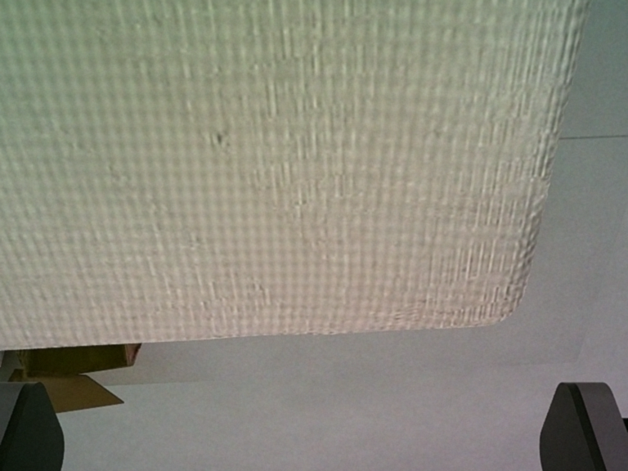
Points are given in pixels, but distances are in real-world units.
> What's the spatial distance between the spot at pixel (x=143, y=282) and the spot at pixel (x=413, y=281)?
~7.7 in
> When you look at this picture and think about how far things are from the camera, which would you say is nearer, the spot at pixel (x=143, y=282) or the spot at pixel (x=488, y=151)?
the spot at pixel (x=488, y=151)
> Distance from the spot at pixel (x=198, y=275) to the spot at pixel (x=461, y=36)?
~9.7 in
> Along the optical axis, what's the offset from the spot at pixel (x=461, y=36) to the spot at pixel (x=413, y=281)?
~5.1 in
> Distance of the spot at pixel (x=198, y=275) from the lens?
~20.4 in
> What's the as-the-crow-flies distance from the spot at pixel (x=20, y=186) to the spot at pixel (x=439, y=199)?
~10.6 in
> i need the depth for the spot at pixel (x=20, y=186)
~18.1 in
